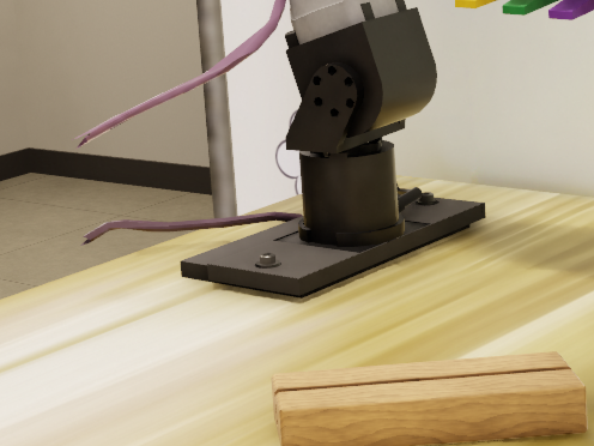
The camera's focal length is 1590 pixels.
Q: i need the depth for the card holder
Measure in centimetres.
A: 72.9cm
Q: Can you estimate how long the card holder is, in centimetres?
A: 14.2cm
